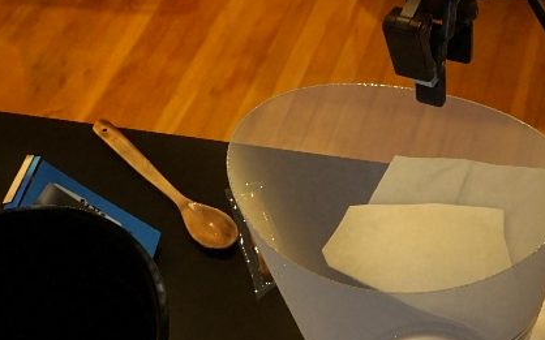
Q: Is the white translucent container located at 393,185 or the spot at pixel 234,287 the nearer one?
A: the white translucent container located at 393,185
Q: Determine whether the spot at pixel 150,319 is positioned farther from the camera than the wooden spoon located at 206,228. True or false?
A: false
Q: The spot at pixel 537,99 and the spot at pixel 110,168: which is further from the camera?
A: the spot at pixel 537,99
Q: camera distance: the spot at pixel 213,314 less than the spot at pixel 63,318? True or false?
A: false
